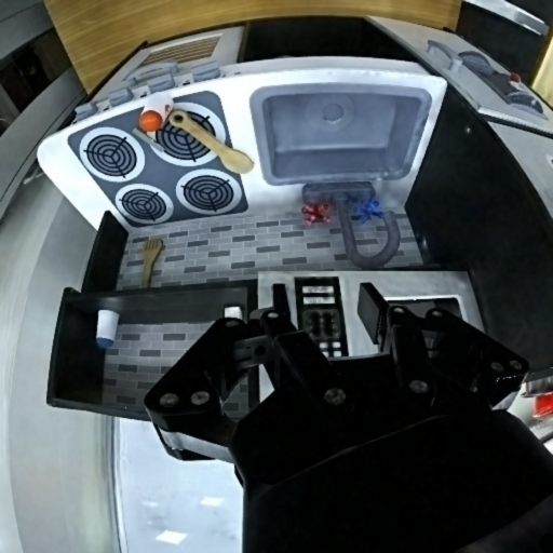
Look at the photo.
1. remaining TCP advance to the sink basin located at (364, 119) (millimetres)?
314 millimetres
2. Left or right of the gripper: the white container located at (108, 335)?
left
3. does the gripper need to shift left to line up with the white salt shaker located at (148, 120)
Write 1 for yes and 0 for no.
1
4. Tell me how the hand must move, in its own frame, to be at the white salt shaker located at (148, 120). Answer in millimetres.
173 millimetres left, 148 millimetres up, 159 millimetres forward
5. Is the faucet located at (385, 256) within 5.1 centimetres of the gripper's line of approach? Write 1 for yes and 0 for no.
0
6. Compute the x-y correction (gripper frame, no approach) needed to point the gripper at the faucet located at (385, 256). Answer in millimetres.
123 millimetres right, 29 millimetres down
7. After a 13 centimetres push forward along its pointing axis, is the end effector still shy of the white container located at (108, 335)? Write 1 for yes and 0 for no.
1
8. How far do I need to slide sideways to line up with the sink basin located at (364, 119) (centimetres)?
12.7 centimetres right
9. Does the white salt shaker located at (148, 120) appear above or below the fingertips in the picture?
above
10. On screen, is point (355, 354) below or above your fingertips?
below
